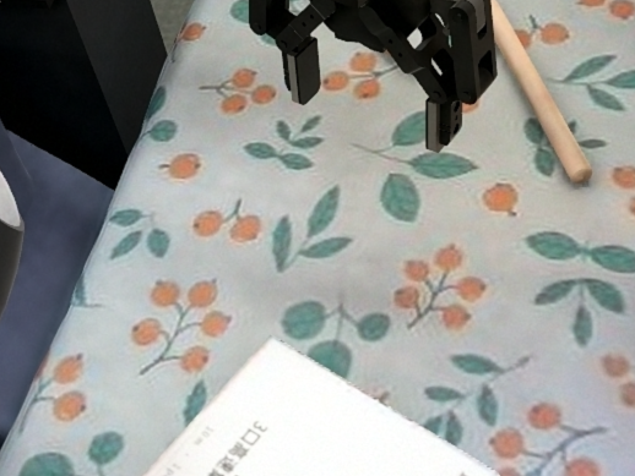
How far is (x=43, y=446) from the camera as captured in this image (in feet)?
2.389

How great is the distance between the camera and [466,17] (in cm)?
56.9

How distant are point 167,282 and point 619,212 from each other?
0.316m

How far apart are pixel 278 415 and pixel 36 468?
0.552 ft

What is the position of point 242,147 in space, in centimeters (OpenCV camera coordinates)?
(-5.7, -6.9, 86.6)

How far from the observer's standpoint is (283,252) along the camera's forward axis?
0.798 m

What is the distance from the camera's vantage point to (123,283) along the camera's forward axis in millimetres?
801

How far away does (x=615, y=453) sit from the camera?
0.671 metres

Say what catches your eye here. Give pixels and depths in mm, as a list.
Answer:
- wooden stick [508, 39]: 877 mm

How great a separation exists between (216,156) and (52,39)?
0.933 ft

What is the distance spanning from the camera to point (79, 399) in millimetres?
746

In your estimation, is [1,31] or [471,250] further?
[1,31]

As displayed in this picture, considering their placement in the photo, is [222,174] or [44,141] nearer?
[222,174]

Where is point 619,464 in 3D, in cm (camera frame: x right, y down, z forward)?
(17.7, 13.3, 66.6)

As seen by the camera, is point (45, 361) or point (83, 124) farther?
point (83, 124)

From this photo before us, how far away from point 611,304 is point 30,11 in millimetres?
595

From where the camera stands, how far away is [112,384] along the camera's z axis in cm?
74.9

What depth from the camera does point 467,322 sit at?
741 mm
